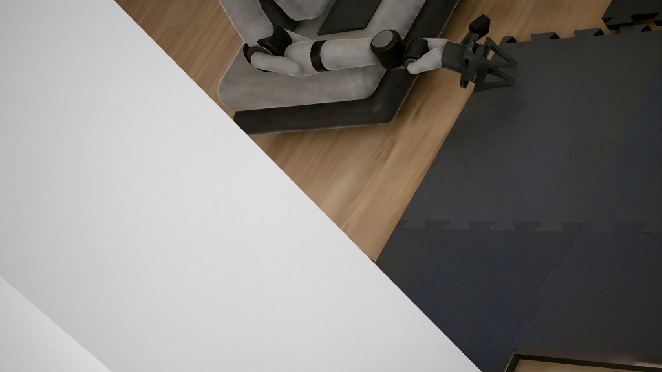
The surface at 509,318 is how far from the camera? (in meters)
Answer: 3.3 meters
Out of the surface at 268,8 and the surface at 376,351, which is closer in?
Answer: the surface at 376,351
What's the straight distance from the surface at 509,318 over to the surface at 273,119? (in meters)
Answer: 1.0 meters
